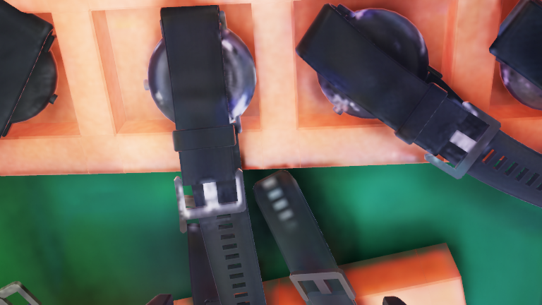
Euclidean distance to point <39, 40> from fingertips (millimetres) = 154
vertical aim offset for point <82, 94>, gripper frame (millimetres) = 9 up
remaining stroke from fingertips to point <57, 103> (millimetres) = 135
point <57, 103> horizontal side vs hand = left
forward reach from fingertips to point <82, 94> (millimetres) = 119
point <82, 94> L-R distance from jaws (millimetres) = 82 left
